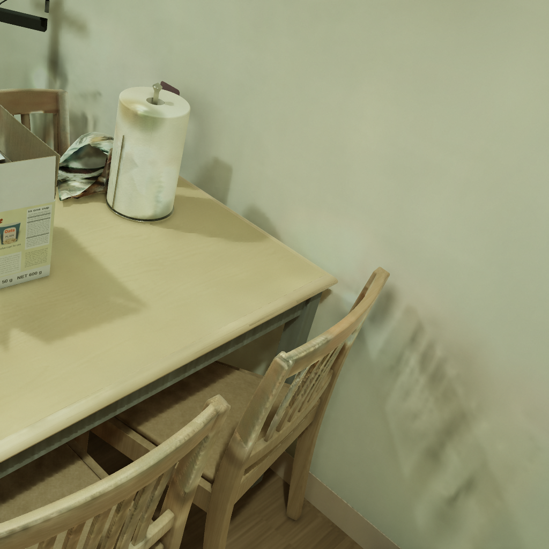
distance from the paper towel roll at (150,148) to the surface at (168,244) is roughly 0.23 metres
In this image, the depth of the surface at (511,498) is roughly 1.80 metres.
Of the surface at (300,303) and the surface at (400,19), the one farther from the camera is the surface at (300,303).
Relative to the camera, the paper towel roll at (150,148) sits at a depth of 1.77 metres.
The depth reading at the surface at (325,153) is 1.86 metres.
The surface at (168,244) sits 1.84 metres from the camera.
